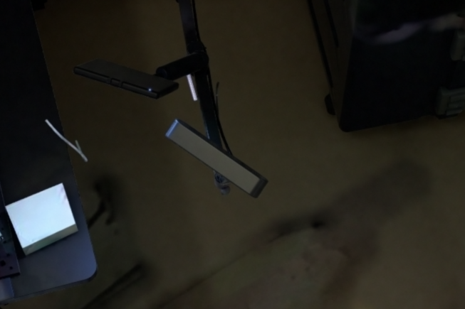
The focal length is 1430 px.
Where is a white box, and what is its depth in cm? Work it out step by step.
Position in the image: (45, 219)
Edge pixels: (15, 230), (70, 208)
Span in the image = sqrt((70 - 15)^2 + (230 - 208)^2) = 59 px
True span: about 10.4 cm
Depth = focal length * true span / span in the image = 1430 * 10.4 / 59 = 252.1 cm
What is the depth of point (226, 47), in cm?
367.3
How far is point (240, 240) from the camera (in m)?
3.48
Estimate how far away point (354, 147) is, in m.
3.58
